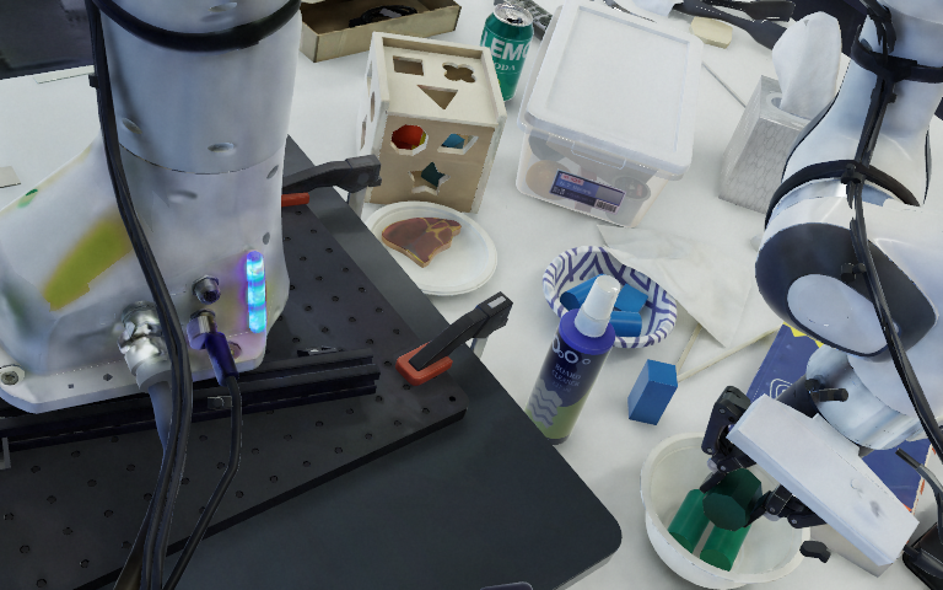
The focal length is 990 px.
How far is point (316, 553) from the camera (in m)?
0.64
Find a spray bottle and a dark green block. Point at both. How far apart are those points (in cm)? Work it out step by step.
Spray bottle: pixel (581, 336), depth ≈ 85.4 cm
Dark green block: pixel (739, 495), depth ≈ 83.2 cm
Difference in the image plane ≈ 18.7 cm
Depth difference = 85.4 - 83.2 = 2.2 cm
Total distance = √(difference in the image plane² + depth difference²) = √(18.7² + 2.2²) = 18.8 cm
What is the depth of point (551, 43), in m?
1.25
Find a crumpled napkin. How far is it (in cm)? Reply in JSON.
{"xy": [725, 284], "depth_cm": 116.4}
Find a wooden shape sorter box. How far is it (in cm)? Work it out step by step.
Location: (436, 96)
Edge pixels: (420, 201), (442, 40)
Size in pixels = √((442 - 420)² + (201 - 40)²) = 162 px
Physical size ≈ 19.1 cm
Distance from the camera = focal length · physical size / size in pixels = 990 · 19.1 / 162 = 116.7 cm
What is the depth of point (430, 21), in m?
1.42
